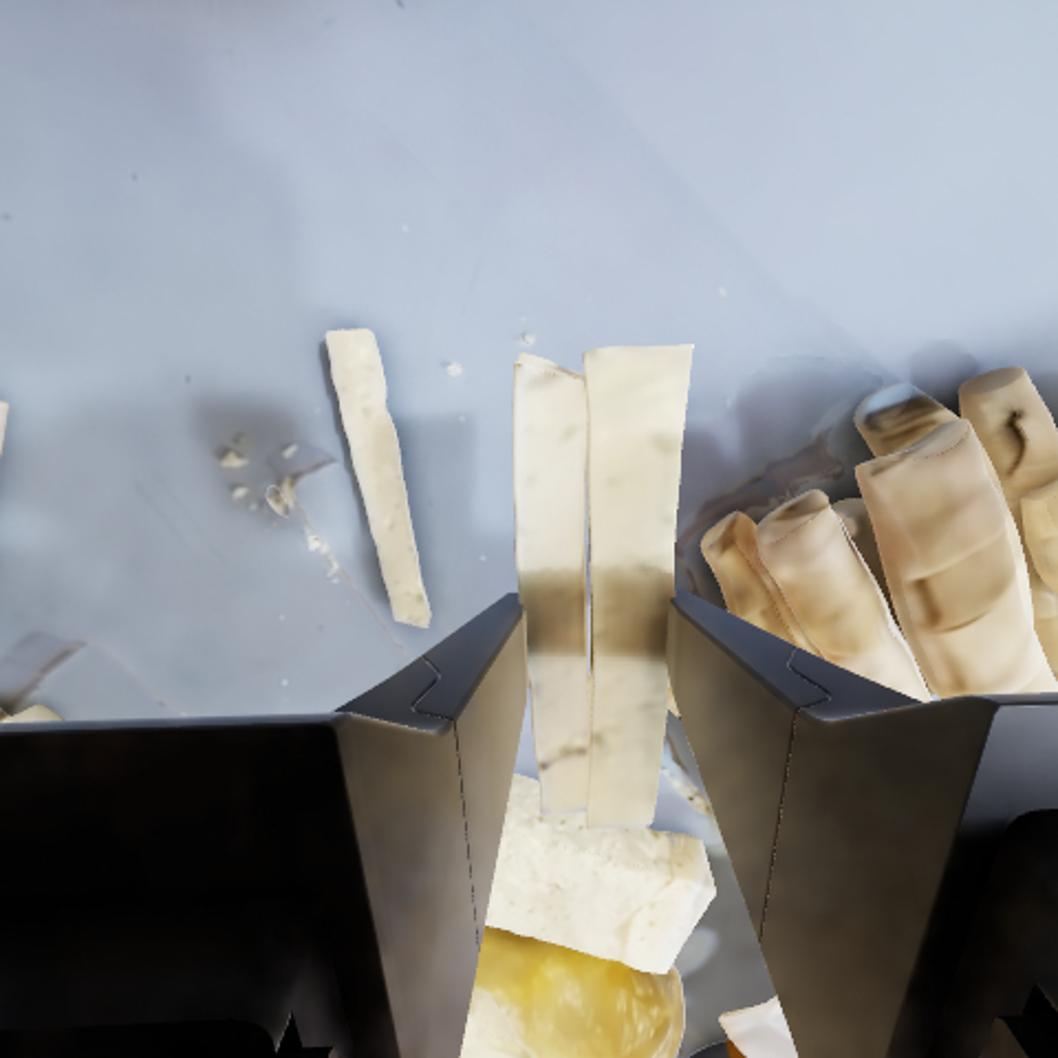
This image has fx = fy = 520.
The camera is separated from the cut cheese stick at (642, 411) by 3 in.
